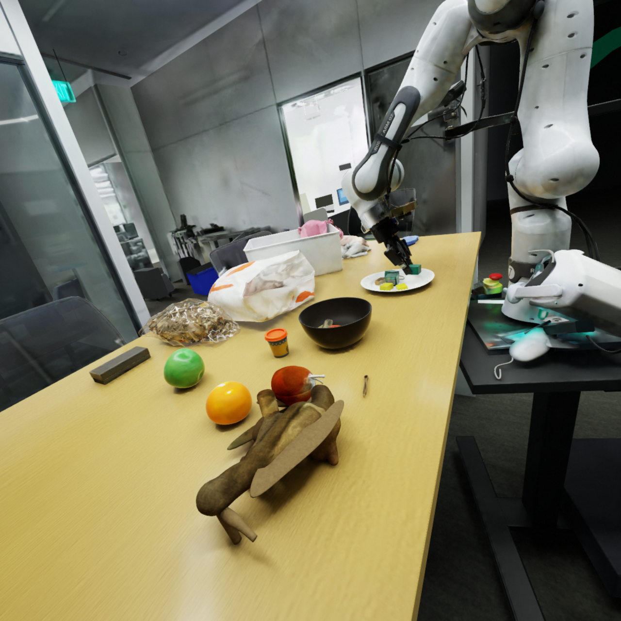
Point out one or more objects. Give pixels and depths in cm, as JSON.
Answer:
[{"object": "dark rectangular block", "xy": [138, 353], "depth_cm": 80.3}, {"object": "white gadget", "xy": [524, 349], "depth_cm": 63.1}, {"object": "black bowl", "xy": [356, 328], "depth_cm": 64.8}]

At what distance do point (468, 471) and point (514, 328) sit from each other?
733 millimetres

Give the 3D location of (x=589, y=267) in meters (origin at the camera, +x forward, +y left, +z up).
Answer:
(0.545, -0.491, 0.076)

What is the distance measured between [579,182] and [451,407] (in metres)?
0.47

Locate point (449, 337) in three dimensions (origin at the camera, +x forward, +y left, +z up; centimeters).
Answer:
(64.4, -29.0, -5.7)

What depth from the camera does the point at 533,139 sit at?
0.60 m

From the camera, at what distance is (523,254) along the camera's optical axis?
713 millimetres

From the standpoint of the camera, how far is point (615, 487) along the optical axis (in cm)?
95.1

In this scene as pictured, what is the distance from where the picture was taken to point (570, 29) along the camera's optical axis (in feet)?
1.77

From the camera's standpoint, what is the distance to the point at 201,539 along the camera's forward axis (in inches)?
13.96

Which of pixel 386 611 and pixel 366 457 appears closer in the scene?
pixel 386 611

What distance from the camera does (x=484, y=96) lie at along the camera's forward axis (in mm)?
732

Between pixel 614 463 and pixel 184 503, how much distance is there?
1340 millimetres

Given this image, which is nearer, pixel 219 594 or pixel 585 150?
pixel 219 594

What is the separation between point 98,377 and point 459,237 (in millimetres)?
1414

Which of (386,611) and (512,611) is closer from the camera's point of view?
(386,611)

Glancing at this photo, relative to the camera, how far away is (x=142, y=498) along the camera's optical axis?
1.381 feet

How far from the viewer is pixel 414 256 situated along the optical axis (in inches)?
49.01
